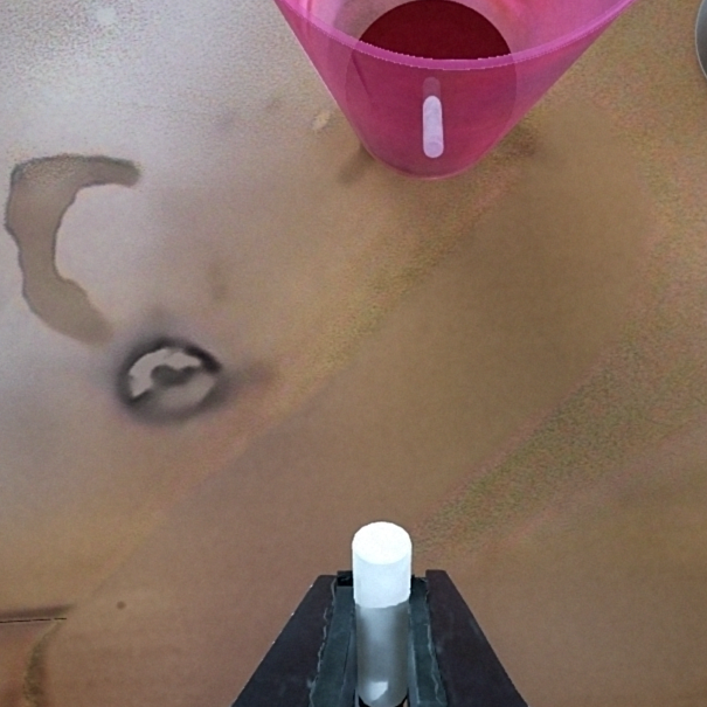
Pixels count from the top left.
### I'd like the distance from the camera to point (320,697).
6cm

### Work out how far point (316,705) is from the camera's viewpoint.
6cm

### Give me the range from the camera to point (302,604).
8cm

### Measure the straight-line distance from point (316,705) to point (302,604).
2cm

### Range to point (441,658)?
7cm

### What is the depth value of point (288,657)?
7cm

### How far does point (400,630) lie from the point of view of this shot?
8cm

